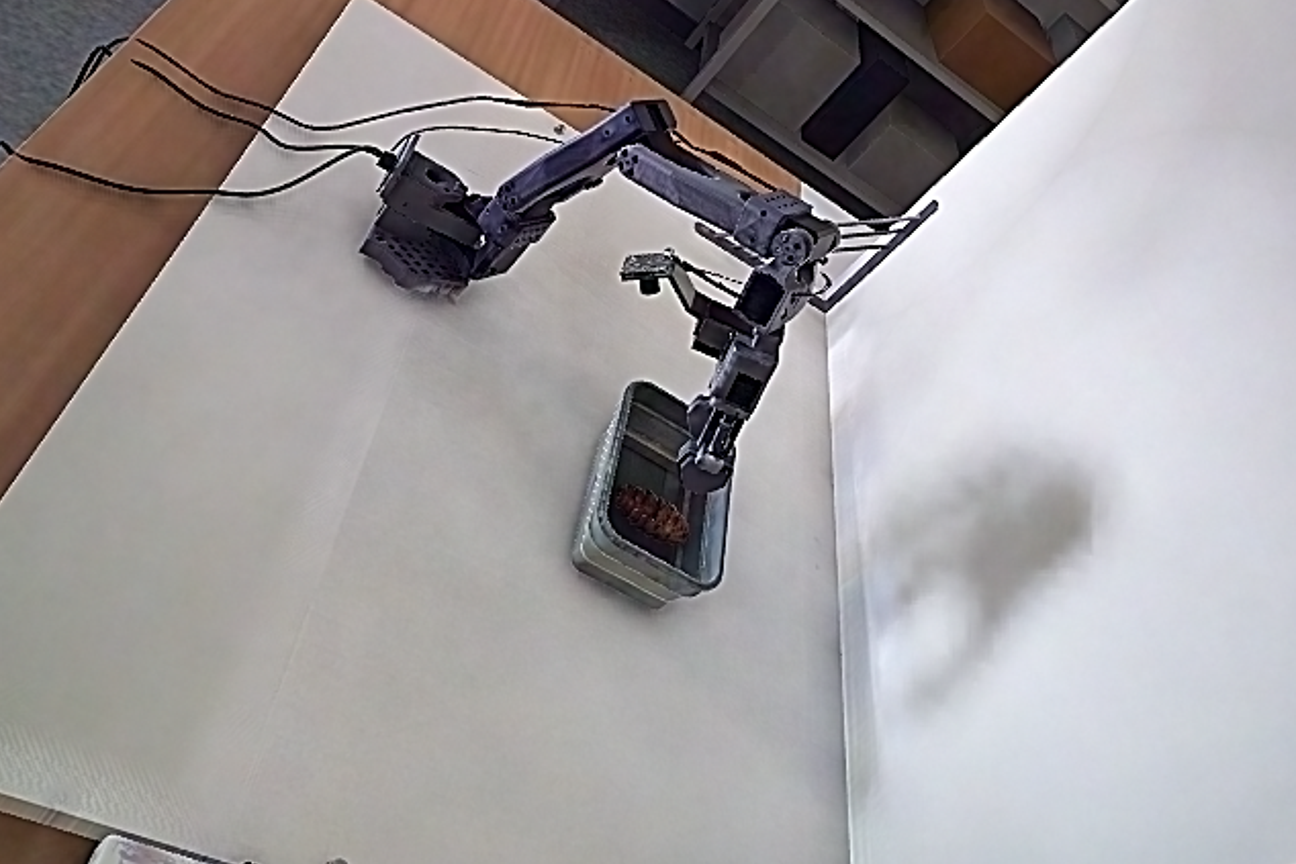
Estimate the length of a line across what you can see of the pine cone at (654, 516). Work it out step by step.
Real span ≈ 6.5 cm
Edges: (617, 494), (688, 537)
Span in the image = √((688 - 617)² + (537 - 494)²) = 83 px
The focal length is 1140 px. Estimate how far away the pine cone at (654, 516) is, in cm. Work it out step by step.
Depth = focal length · real span / span in the image = 1140 · 6.5 / 83 = 89.3 cm
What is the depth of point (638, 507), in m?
0.888
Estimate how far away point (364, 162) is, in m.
0.973
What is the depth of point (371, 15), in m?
1.114
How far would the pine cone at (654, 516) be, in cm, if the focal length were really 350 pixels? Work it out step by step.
Depth = focal length · real span / span in the image = 350 · 6.5 / 83 = 27.4 cm
